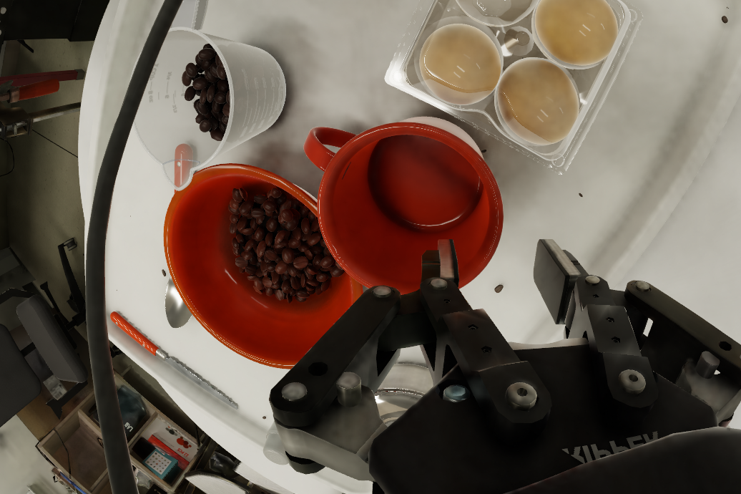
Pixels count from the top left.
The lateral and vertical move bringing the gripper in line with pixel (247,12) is 16 centimetres left and 13 centimetres up.
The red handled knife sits 44 centimetres from the gripper's fingertips.
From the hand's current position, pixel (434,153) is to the left.
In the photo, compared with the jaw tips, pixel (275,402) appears lower.
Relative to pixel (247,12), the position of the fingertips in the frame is lower.
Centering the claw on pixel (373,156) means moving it 7 centimetres left and 3 centimetres up.
